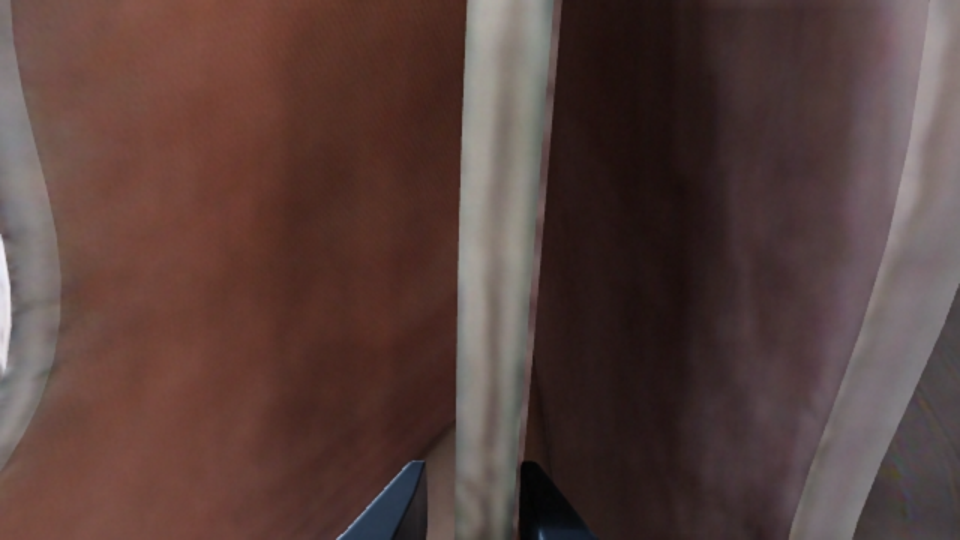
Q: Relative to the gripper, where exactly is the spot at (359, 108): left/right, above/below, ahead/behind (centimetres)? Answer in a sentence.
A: The arm brings its fingertips to the spot at (359, 108) by translating the gripper 3.8 cm to the left, 6.4 cm up and 9.8 cm forward.
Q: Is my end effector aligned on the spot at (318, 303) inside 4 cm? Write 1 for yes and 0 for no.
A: 0
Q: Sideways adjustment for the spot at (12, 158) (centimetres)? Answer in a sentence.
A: The horizontal offset in the image from the tool tip to the spot at (12, 158) is 9.4 cm to the left.
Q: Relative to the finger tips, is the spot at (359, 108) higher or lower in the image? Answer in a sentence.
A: The spot at (359, 108) is higher in the image.
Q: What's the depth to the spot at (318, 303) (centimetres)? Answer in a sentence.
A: The image puts the spot at (318, 303) at a depth of 21.3 cm.
